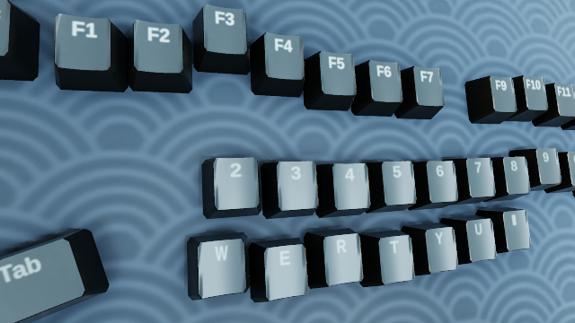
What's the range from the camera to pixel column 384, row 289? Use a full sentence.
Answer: As far as I can tell, pixel column 384, row 289 is 11.1 cm from the camera.
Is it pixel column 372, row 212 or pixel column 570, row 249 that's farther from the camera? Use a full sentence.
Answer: From the camera's viewpoint, the farther of pixel column 372, row 212 and pixel column 570, row 249 is pixel column 570, row 249.
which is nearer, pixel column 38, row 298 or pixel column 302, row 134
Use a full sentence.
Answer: Of pixel column 38, row 298 and pixel column 302, row 134, the camera is closer to pixel column 38, row 298.
